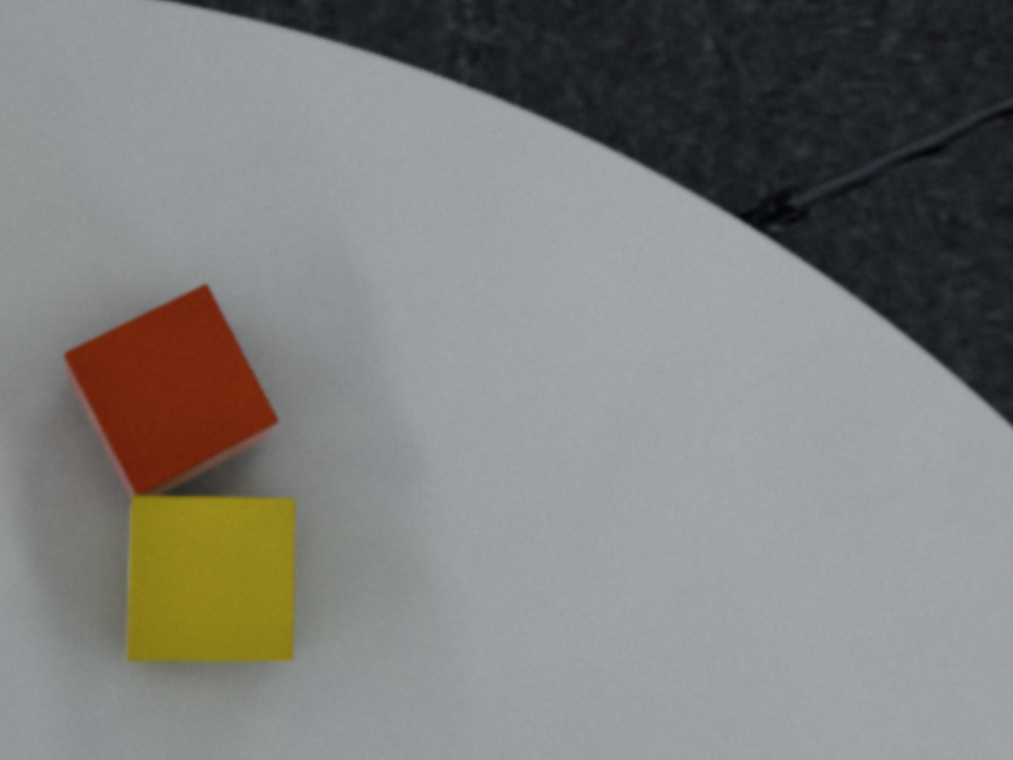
the red cube seen at 160,382 breadth: 0.05 m
the yellow cube seen at 231,551 grip opening: 0.05 m
depth to the yellow cube seen at 231,551: 0.48 m
